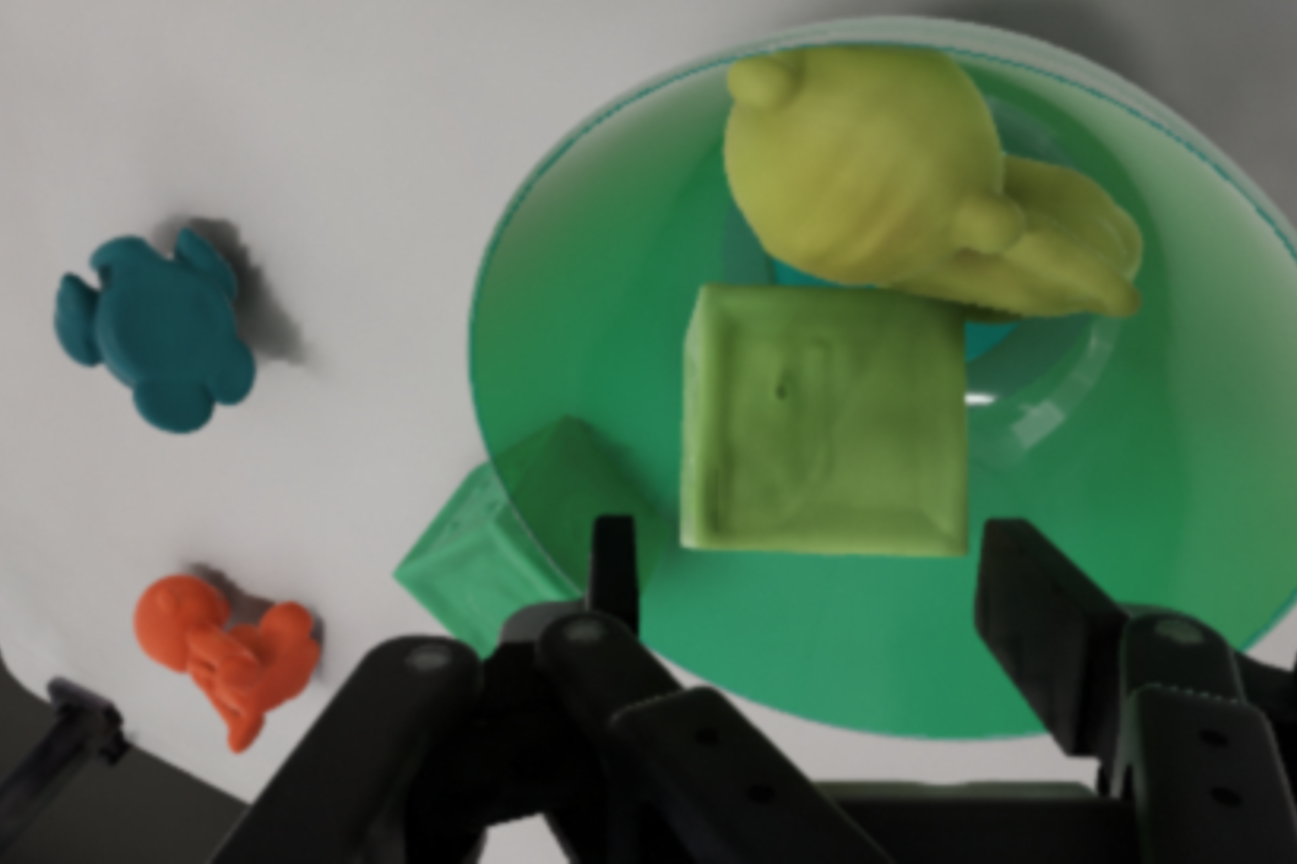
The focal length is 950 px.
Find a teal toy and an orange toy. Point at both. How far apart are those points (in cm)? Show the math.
Teal toy: at (197, 362), depth ≈ 29.9 cm
Orange toy: at (162, 615), depth ≈ 42.1 cm
Difference across the image ≈ 12.7 cm
Depth difference = 42.1 − 29.9 = 12.2 cm
Distance = √(difference across the image² + depth difference²) = √(12.7² + 12.2²) = 17.6 cm
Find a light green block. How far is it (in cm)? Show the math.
Position in the image: (824, 457)
Edge pixels: (683, 416), (967, 423)
Size in the image = √((967 − 683)² + (423 − 416)²) = 284 px
Physical size ≈ 5.8 cm
Distance = focal length × physical size ÷ size in the image = 950 × 5.8 ÷ 284 = 19.4 cm
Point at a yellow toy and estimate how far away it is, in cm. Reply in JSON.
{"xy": [934, 191], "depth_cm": 14.5}
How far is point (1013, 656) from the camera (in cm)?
15.1
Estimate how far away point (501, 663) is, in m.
0.121
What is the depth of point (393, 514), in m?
0.368
